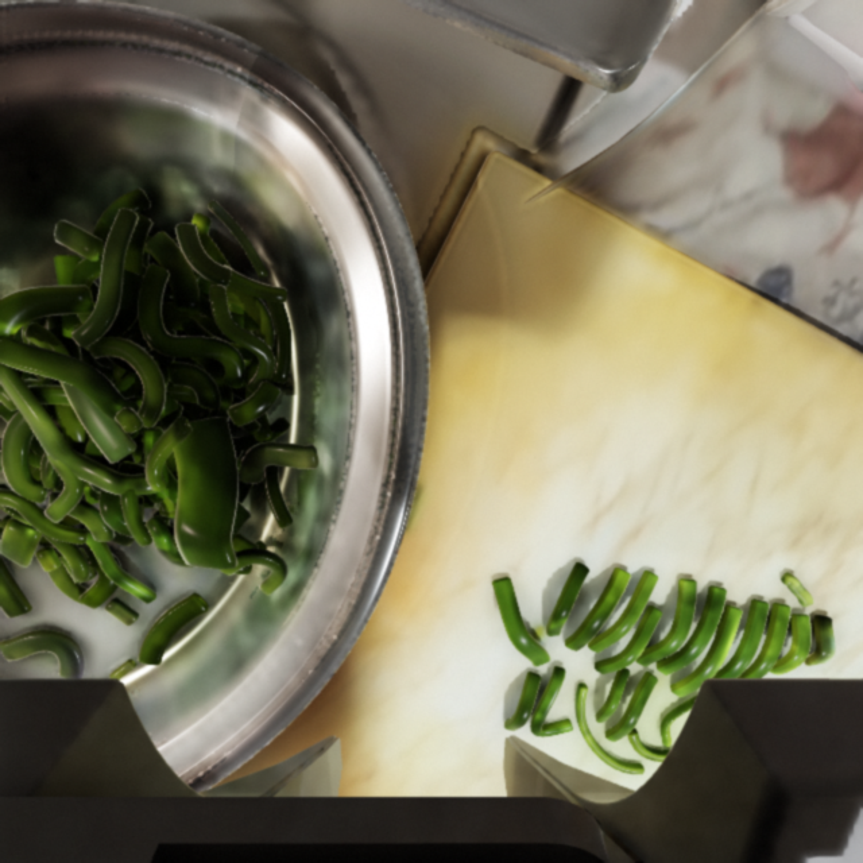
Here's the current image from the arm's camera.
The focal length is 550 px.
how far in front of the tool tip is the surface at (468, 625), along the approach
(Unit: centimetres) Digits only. 8.0
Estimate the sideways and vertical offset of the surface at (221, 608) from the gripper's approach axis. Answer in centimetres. left by 8.6 and down by 2.1
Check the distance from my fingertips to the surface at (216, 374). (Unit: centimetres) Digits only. 13.5
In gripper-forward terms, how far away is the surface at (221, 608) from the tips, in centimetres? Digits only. 8.3
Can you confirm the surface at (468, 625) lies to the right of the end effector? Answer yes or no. Yes.
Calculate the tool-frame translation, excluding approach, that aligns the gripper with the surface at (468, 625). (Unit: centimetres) right by 1.8 and down by 2.7
